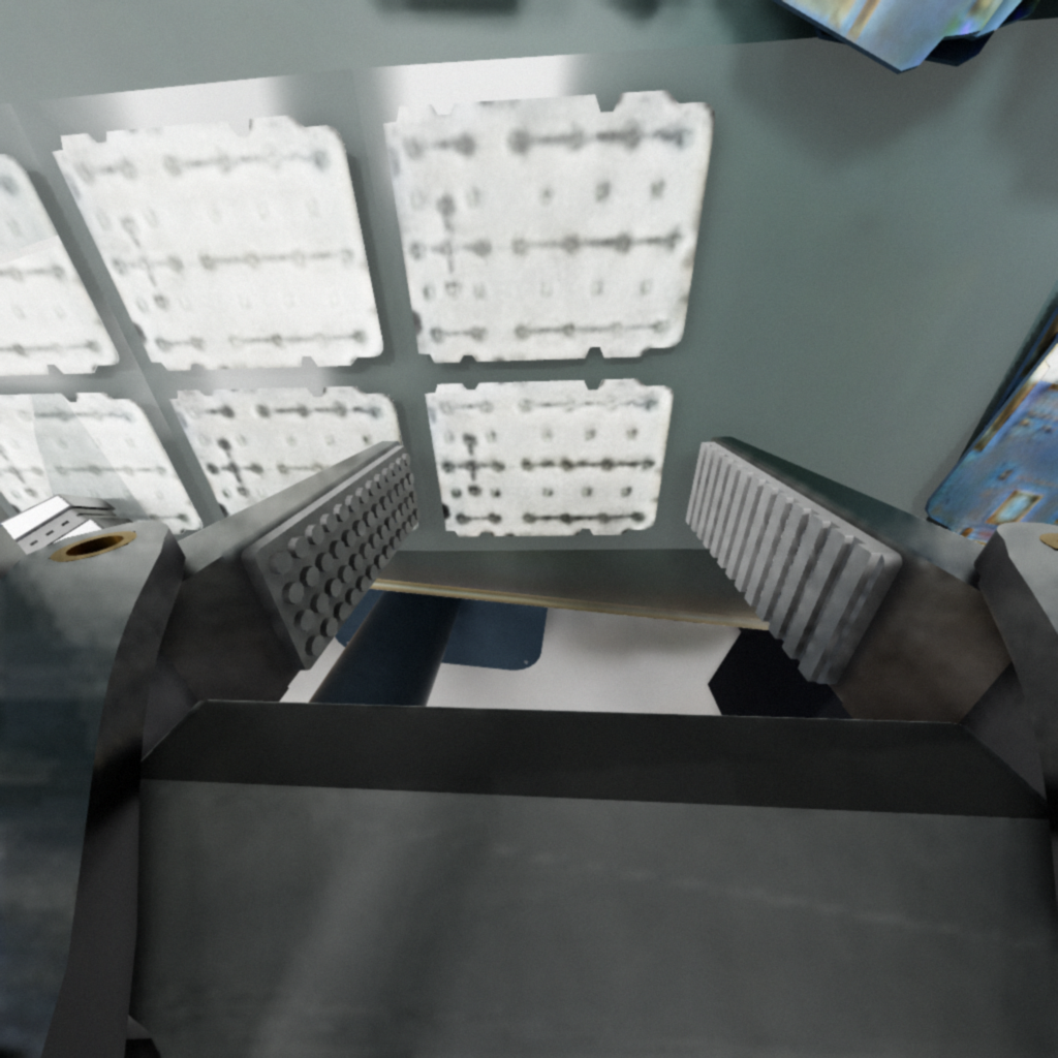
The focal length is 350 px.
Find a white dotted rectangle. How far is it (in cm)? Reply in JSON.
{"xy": [32, 306], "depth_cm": 9.7}
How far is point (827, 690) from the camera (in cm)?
81.2
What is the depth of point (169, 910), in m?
0.016
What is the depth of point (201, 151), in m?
0.080
